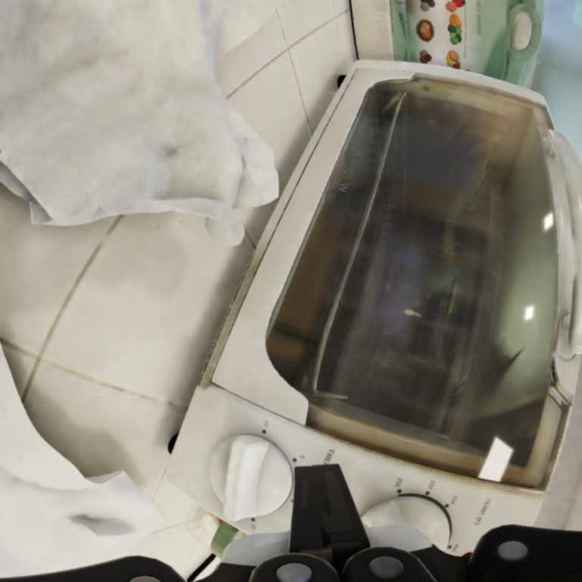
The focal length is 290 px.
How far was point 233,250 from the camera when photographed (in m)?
0.171

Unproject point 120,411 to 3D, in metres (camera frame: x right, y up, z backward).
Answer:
(-0.081, -0.057, -0.116)

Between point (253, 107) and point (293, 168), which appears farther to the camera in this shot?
point (293, 168)

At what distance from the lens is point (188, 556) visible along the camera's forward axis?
0.657ft

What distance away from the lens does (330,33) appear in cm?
19.4

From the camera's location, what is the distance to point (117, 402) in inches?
4.46

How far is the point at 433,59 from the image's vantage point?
0.217 m

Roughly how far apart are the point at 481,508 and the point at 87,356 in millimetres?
176

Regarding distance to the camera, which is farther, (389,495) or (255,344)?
(255,344)

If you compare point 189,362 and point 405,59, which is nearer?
point 189,362

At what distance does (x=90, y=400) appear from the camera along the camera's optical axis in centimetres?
9.9

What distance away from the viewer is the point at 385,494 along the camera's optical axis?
0.319 ft

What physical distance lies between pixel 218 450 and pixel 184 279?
0.277 feet

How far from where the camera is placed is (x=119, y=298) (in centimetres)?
10.6

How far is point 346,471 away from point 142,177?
12.9cm

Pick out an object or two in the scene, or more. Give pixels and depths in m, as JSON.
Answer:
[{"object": "green lidded container", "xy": [505, 70], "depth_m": 0.188}]

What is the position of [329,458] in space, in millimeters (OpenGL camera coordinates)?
(16, -71, -110)
